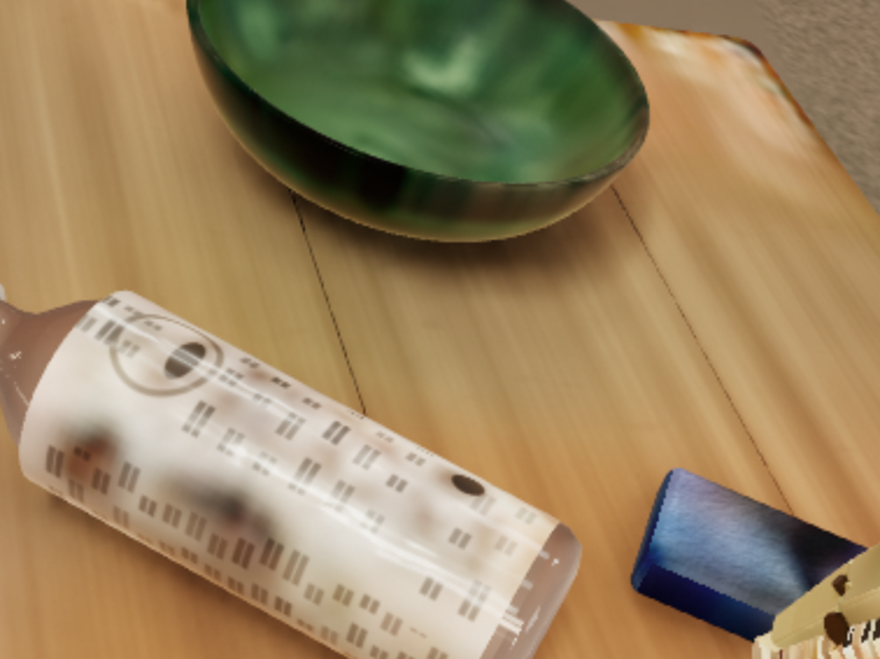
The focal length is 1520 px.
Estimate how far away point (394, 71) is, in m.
0.685
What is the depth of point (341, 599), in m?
0.425
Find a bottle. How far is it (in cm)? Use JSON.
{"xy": [278, 520], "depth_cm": 42.4}
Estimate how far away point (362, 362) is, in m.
0.562
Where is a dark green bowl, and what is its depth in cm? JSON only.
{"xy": [355, 59], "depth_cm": 68.0}
